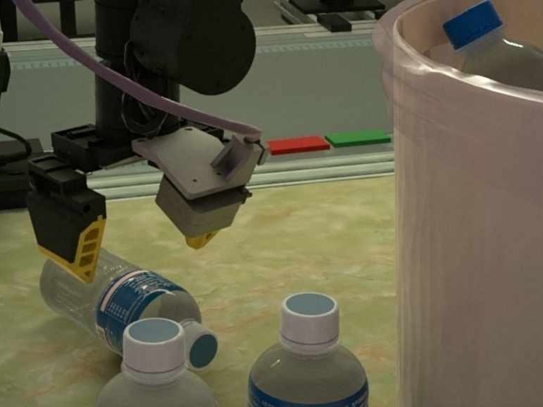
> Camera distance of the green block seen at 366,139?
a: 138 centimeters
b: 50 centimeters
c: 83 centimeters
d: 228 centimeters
a
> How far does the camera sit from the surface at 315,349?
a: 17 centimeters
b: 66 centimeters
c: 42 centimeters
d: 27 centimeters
b
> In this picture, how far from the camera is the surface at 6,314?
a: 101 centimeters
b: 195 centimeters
a
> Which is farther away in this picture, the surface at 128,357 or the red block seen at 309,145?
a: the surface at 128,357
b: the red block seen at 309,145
b
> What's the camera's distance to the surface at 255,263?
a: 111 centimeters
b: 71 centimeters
a
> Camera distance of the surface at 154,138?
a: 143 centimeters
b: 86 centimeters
b
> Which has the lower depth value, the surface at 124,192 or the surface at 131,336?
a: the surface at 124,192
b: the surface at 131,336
b
